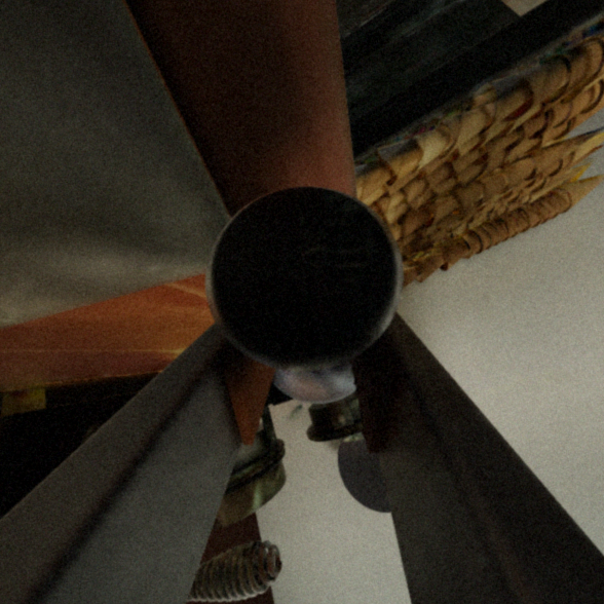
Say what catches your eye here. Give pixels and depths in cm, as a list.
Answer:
- metal cone form [339,279]: 2.3 cm

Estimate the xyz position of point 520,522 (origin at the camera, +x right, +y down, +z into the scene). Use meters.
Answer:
(0.017, 0.017, 0.016)

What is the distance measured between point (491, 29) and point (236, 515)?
3.738ft

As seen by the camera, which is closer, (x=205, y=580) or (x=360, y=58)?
(x=205, y=580)

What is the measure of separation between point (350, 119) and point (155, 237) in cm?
66.6

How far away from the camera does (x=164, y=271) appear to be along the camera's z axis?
9.7cm

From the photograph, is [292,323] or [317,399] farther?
[317,399]

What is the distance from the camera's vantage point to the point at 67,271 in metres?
0.081

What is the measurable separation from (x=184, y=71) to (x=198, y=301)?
0.376ft

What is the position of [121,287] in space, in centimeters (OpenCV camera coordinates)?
(-7.8, -0.7, 9.8)

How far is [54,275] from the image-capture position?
81 mm

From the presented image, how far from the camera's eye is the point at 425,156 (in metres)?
0.357

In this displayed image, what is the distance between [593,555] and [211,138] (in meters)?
0.086

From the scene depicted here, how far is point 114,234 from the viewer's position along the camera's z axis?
7.2cm

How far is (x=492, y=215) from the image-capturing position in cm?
61.1

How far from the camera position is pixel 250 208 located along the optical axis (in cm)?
2.6

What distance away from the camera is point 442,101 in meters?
0.351

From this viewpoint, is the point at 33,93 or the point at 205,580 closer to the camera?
the point at 33,93
